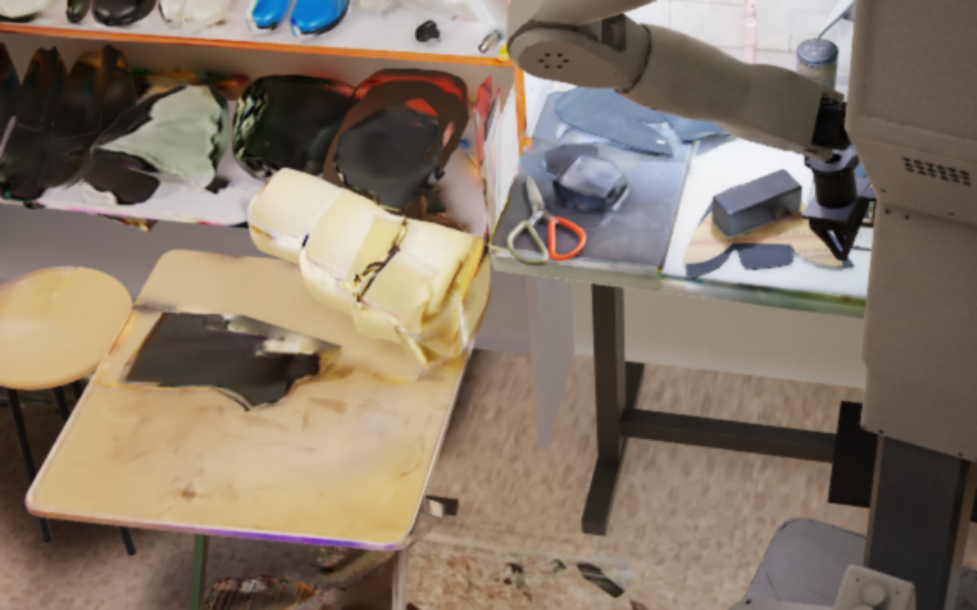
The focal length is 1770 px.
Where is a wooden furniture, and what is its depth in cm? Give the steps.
Pixel: (371, 484)
Opposite edges: (70, 415), (437, 457)
Apparent size = √((437 − 70)² + (457 − 415)²) = 369 px
Physical size ≈ 59.8 cm
Depth = focal length × physical size ÷ apparent size = 1770 × 59.8 ÷ 369 = 286.8 cm
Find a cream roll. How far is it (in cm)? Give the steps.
Pixel: (365, 260)
Opposite edges: (250, 202), (479, 316)
Apparent size = √((479 − 250)² + (316 − 202)²) = 256 px
Physical size ≈ 41.0 cm
Depth = focal length × physical size ÷ apparent size = 1770 × 41.0 ÷ 256 = 283.5 cm
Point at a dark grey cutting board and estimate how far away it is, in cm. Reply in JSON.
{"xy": [640, 234], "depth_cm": 267.1}
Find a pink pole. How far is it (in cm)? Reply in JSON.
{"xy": [747, 23], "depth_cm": 282.8}
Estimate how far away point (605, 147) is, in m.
2.833
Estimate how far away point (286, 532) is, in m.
2.572
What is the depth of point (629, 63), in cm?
221.2
